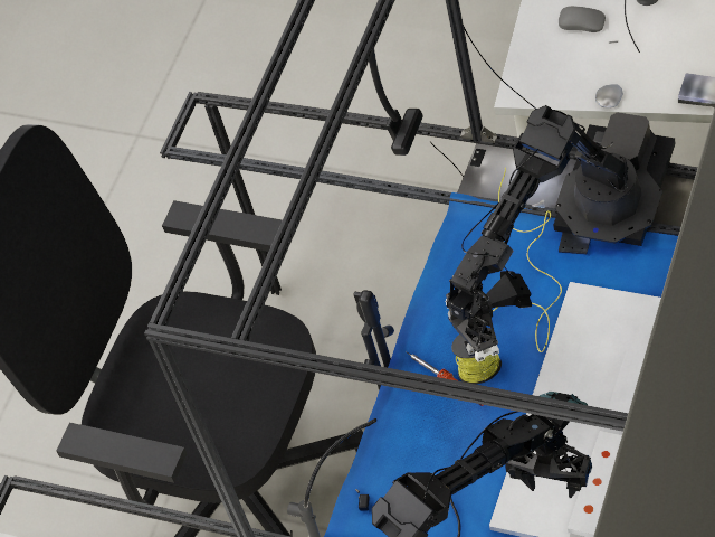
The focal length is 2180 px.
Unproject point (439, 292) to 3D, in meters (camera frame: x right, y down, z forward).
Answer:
(0.167, 0.049, 4.451)

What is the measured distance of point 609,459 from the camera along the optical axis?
411.9cm

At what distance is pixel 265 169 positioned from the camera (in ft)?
15.420

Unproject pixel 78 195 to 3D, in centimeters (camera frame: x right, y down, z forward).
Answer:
(-58.6, -15.4, 459.0)

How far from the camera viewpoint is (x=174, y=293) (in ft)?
10.749

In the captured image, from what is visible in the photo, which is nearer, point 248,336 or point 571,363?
point 248,336

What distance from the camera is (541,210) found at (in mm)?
4510

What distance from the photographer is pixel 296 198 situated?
334.7 cm

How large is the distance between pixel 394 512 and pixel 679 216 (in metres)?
1.138

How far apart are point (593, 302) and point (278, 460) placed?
2.548 ft

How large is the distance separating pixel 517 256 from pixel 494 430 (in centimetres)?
77.3

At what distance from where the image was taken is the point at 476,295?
159.65 inches

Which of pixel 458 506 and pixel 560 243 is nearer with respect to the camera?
pixel 458 506

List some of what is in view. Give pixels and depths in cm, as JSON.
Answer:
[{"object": "mouse", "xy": [590, 15], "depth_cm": 480.3}]

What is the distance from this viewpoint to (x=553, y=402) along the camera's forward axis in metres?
3.050

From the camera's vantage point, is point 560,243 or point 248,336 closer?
point 248,336

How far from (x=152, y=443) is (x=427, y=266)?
2.189 feet

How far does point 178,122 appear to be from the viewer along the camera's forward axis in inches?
189.91
